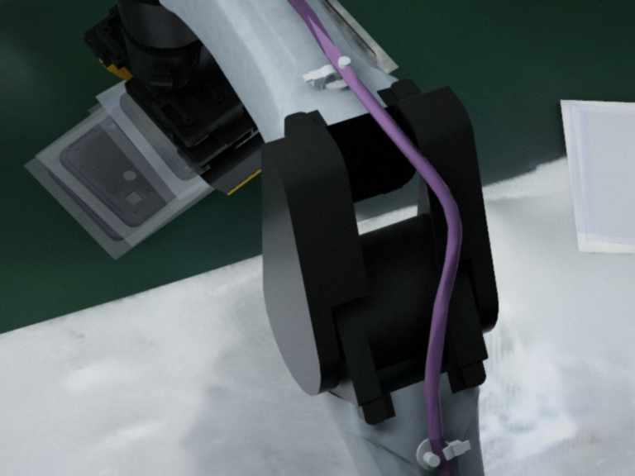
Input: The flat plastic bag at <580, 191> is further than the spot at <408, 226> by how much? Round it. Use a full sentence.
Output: In this image, the flat plastic bag at <580, 191> is behind the spot at <408, 226> by roughly 39 cm.
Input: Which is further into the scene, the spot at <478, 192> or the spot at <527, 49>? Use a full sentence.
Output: Comparing the spot at <478, 192> with the spot at <527, 49>, the object at greater depth is the spot at <527, 49>.
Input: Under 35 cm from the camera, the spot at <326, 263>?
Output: nope
